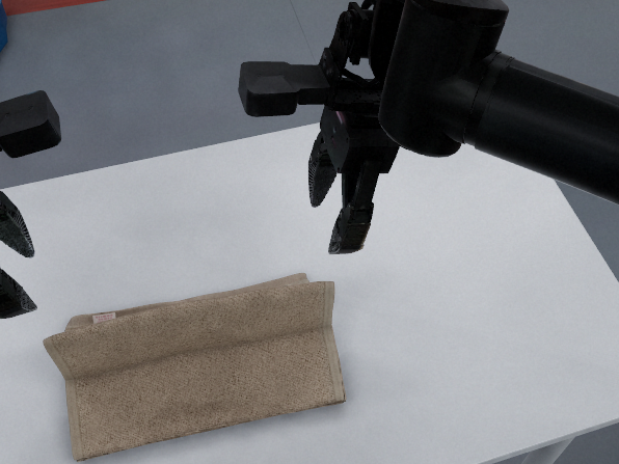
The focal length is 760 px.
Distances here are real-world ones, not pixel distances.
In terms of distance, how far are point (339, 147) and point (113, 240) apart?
488 mm

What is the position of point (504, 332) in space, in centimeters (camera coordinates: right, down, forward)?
(26.4, 13.7, 101.8)

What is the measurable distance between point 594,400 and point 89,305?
26.71 inches

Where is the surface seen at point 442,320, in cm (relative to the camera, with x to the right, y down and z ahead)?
(18.2, 12.1, 102.8)

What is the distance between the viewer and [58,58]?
2.49m

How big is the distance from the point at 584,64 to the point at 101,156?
62.14 inches

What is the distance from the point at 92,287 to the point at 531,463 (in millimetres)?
777

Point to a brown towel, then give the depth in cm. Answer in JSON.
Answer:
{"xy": [119, 353], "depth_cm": 90.8}

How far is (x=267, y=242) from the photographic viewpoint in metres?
1.10

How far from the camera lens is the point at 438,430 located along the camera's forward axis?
0.94 meters

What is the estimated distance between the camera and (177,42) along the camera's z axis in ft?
8.34

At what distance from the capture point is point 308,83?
2.215 feet

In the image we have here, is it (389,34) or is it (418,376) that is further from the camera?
(418,376)

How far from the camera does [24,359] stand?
98.5 centimetres

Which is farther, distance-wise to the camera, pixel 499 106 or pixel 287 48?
pixel 287 48

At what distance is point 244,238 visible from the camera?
1103 mm

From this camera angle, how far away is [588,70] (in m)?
2.49

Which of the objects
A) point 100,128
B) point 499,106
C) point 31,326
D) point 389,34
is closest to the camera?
point 499,106
